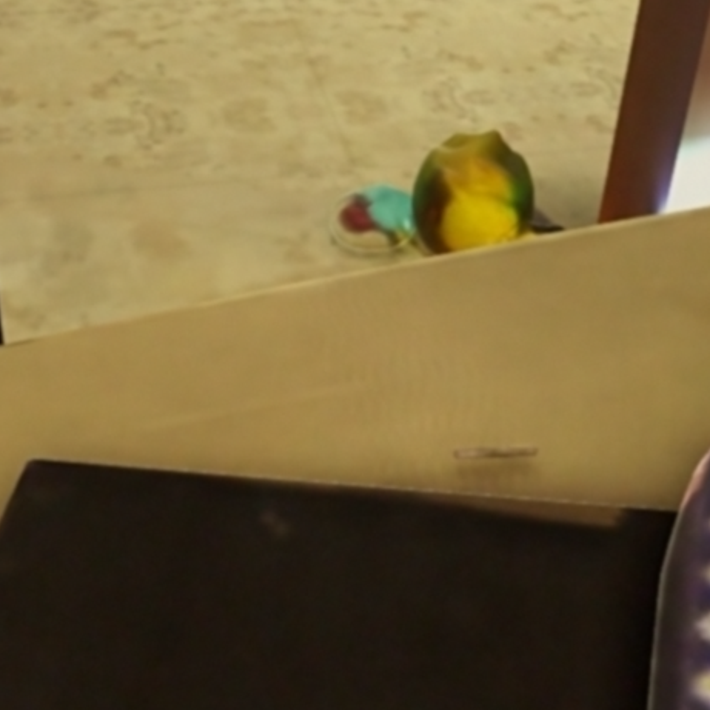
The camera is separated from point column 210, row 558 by 0.235 m.
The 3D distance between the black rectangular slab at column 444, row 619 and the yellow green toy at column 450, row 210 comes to 1.278 m.
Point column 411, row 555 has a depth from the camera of 0.237 m.
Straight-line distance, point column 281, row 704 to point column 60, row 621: 0.037 m.
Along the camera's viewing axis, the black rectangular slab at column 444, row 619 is 0.227 m out.
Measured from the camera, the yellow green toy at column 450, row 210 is 1.488 m away.
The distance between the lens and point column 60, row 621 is 0.224 m.
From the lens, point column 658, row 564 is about 0.238 m away.
